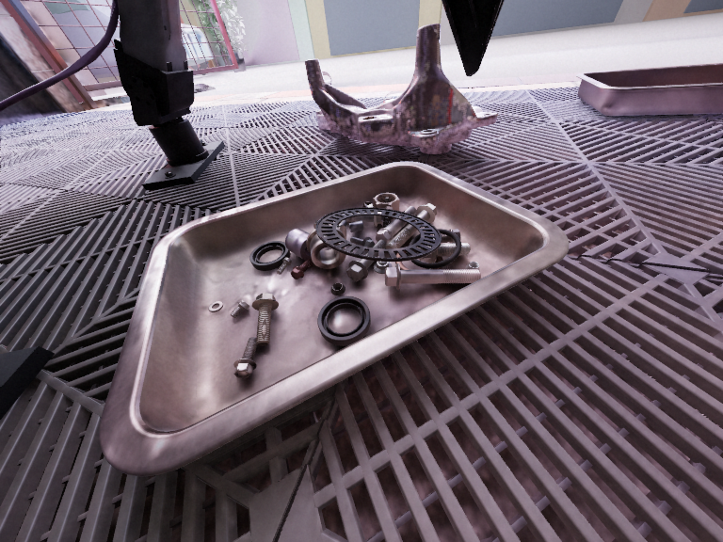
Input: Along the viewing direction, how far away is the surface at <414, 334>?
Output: 11 centimetres
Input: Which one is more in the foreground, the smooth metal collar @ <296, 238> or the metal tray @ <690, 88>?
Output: the smooth metal collar
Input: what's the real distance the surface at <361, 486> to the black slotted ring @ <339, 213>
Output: 18 centimetres
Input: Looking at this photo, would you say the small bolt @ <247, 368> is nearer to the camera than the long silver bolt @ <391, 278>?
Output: yep
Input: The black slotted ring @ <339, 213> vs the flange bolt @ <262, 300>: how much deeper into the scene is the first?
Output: 5 centimetres
